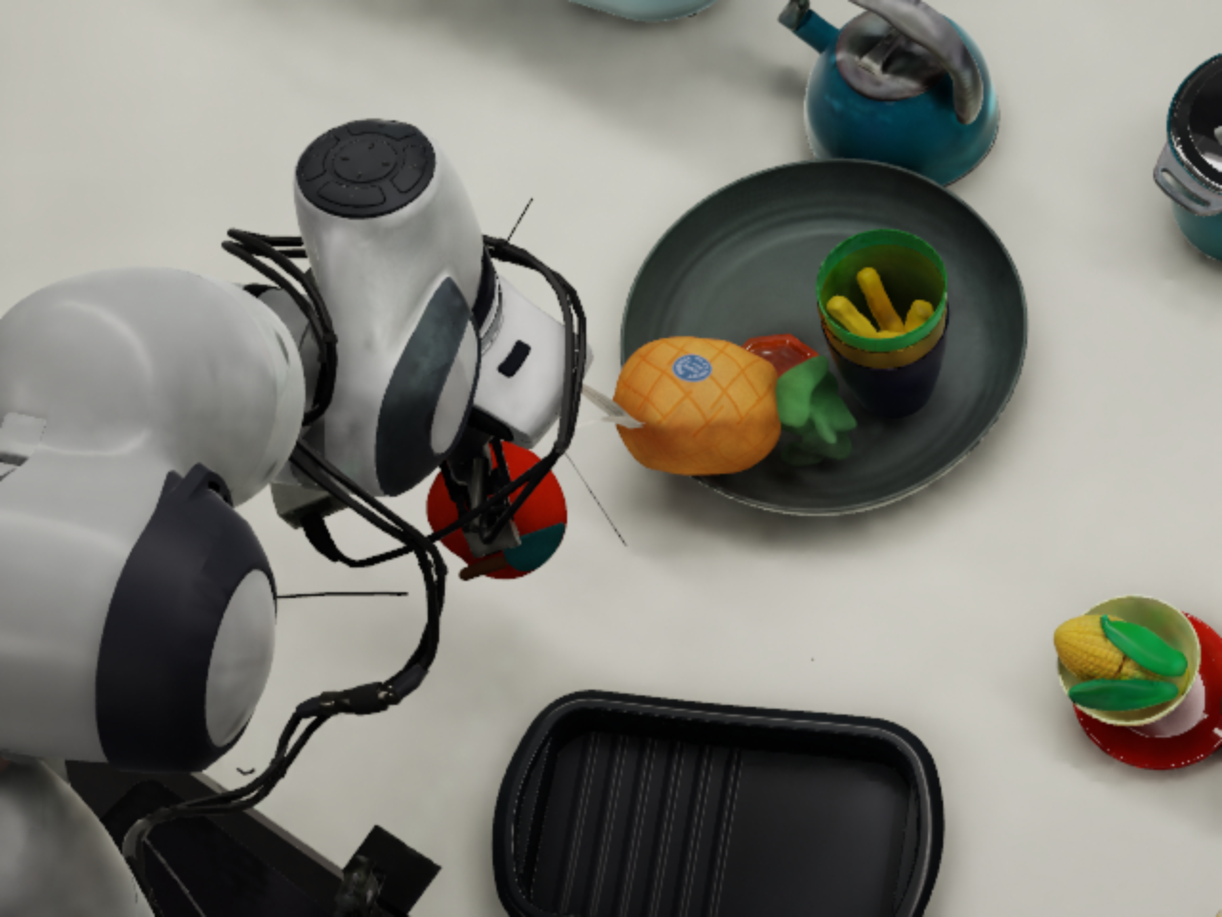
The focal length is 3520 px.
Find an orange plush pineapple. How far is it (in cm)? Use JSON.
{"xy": [730, 413], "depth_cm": 206.3}
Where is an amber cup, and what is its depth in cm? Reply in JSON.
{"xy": [915, 350], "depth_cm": 206.2}
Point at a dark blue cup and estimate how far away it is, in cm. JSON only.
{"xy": [917, 377], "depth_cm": 208.9}
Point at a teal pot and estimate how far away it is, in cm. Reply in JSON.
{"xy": [1196, 224], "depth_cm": 215.5}
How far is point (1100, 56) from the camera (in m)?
2.263
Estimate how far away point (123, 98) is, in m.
2.358
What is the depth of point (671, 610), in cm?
211.6
